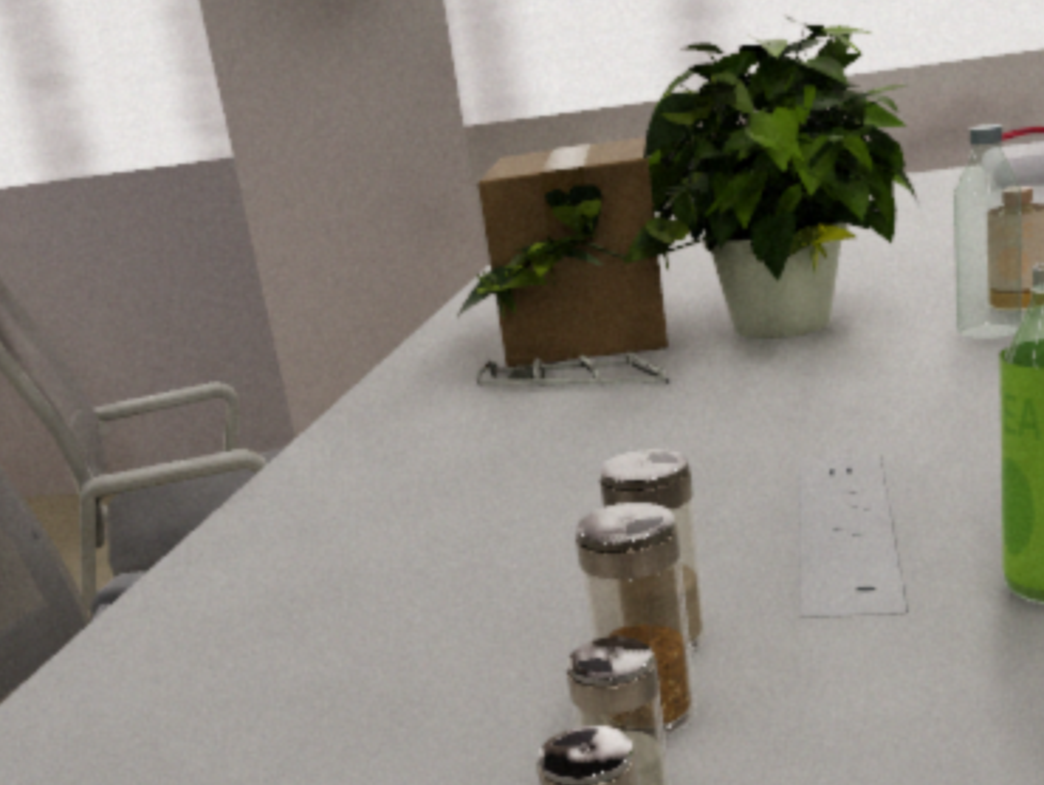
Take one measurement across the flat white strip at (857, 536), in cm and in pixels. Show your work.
Physical size ~ 6.9 cm
Endpoints: (799, 536), (894, 536)
Apparent size = 894 - 799 = 95 px
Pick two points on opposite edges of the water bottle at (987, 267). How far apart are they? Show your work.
Physical size ~ 20.4 cm
Endpoints: (987, 144), (987, 338)
Apparent size = 338 - 144 = 194 px
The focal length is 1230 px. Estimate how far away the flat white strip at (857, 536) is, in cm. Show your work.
Distance from the camera = focal length * physical size / apparent size = 1230 * 6.9 / 95 = 89.3 cm
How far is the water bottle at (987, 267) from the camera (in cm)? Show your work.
Distance from the camera = focal length * physical size / apparent size = 1230 * 20.4 / 194 = 129.3 cm
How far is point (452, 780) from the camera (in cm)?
69.1
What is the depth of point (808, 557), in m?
0.890
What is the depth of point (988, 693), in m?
0.694
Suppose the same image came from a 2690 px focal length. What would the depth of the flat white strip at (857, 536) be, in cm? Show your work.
Distance from the camera = focal length * physical size / apparent size = 2690 * 6.9 / 95 = 195.4 cm
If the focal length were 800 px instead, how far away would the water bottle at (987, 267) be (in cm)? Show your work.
Distance from the camera = focal length * physical size / apparent size = 800 * 20.4 / 194 = 84.1 cm
